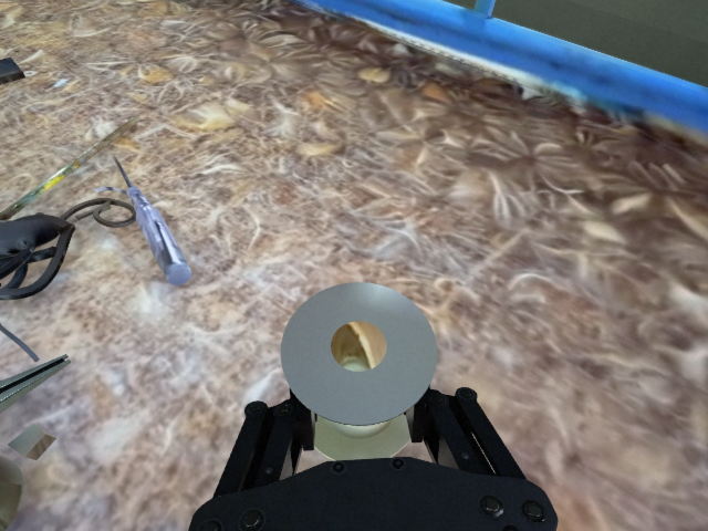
**Question:** Give the 3D distance separating the pale grey spool at (355, 360) and the translucent screwdriver at (156, 241).
1) 8.4 centimetres
2) 14.1 centimetres
**Answer:** 2

**Question:** Estimate the camera's range to the blue metal grille at (449, 38).
1) 252.8 centimetres
2) 75.4 centimetres
3) 138.1 centimetres
4) 41.2 centimetres
**Answer:** 4

**Question:** Are the camera and the pale grey spool at (355, 360) separated by more than 8.6 centimetres?
1) Yes
2) No
**Answer:** 1

**Question:** is the translucent screwdriver at (156, 241) behind the surface at (512, 79) depth-wise
1) No
2) Yes
**Answer:** 1

**Question:** For this image, determine the depth of the surface at (472, 398).
1) 6.7 centimetres
2) 14.4 centimetres
**Answer:** 2

**Question:** What's the as-the-crow-flies distance from the surface at (512, 79) to the surface at (544, 68)?
1) 4.6 centimetres
2) 7.1 centimetres
3) 3.0 centimetres
**Answer:** 3

